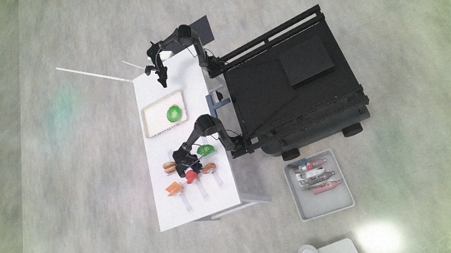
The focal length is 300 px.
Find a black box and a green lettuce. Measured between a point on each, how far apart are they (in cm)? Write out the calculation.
Black box: pixel (306, 58), depth ≈ 177.3 cm
Green lettuce: pixel (174, 111), depth ≈ 212.8 cm
Gap across the image ≈ 88.1 cm
Depth gap = 212.8 − 177.3 = 35.5 cm
Distance = √(gap across the image² + depth gap²) = √(88.1² + 35.5²) = 95.0 cm
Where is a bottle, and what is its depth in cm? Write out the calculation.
Location: (332, 183)
Edges: (312, 191), (340, 181)
Apparent span = √((340 − 312)² + (191 − 181)²) = 30 px
Physical span ≈ 21.4 cm
Distance from the camera = focal length × physical span / apparent span = 300 × 21.4 / 30 = 214.0 cm
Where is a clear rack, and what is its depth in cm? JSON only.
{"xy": [187, 203], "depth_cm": 192.2}
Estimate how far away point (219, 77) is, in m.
2.588
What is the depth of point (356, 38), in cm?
247.9
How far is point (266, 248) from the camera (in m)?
2.381
